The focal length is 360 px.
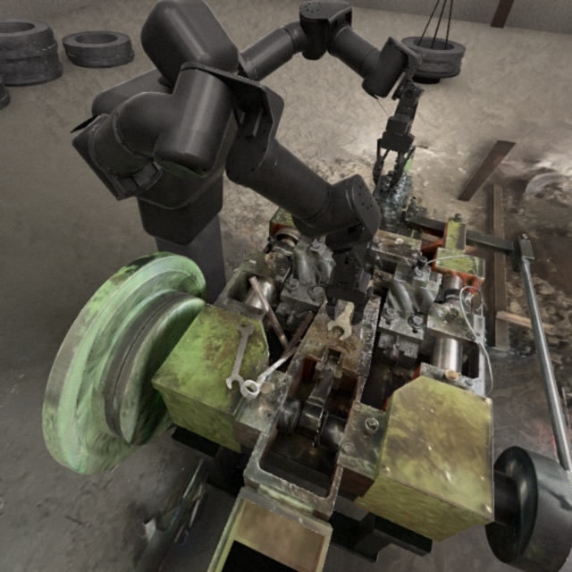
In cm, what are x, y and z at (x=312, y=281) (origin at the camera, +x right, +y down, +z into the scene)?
(7.4, -1.4, 100.7)

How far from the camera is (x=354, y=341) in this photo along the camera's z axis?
85.9 cm

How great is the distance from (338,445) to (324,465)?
0.228ft

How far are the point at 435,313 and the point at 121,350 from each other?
2.452 ft

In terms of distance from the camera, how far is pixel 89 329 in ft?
2.037

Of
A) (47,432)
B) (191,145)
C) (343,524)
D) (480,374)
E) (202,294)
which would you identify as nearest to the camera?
(191,145)

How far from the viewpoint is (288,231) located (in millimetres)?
1127

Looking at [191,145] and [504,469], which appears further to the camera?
[504,469]

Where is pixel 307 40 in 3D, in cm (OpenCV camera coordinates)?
(6.1, -68.5, 100.5)

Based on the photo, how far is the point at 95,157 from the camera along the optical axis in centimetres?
59.7

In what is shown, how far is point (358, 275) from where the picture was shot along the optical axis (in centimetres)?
72.0

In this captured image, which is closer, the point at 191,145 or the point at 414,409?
the point at 191,145

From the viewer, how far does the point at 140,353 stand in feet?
2.235

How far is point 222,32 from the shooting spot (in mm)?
704

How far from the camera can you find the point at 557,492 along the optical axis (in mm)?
602

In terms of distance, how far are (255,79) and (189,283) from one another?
1.913 ft

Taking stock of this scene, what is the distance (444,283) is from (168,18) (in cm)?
91.6
